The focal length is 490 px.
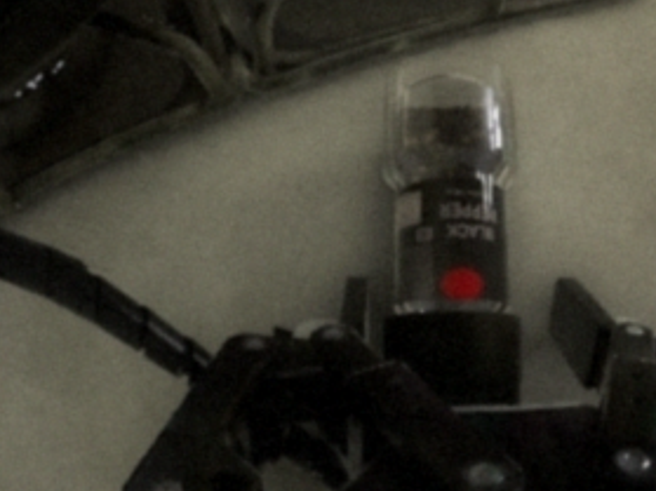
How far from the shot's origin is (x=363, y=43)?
19.3 cm

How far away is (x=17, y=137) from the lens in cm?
21.2

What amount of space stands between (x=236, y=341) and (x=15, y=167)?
17.3 cm

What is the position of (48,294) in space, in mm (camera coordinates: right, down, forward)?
(-69, 12, 108)

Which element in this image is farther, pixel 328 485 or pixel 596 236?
pixel 596 236

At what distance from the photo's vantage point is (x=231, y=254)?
17.3 cm

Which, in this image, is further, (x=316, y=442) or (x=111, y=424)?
(x=111, y=424)

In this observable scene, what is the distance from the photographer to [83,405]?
16.0 cm

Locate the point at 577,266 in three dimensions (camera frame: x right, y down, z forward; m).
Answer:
(0.092, 0.008, 0.166)

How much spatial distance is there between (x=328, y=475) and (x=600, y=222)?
13.7 centimetres

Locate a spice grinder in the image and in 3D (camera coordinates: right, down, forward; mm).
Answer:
[440,123], at (32, -35, 136)

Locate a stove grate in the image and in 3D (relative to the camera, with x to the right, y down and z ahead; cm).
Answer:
(367, 52), at (1.5, -7.8, 18.8)

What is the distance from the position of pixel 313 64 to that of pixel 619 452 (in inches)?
6.68

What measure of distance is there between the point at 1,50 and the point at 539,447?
6.58 inches

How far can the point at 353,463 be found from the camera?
0.100 metres

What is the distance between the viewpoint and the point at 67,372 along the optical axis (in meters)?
0.164

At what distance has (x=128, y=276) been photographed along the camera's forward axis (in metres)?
0.173

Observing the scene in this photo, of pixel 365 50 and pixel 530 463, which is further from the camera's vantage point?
pixel 365 50

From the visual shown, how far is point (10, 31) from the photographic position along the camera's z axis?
11.1 cm
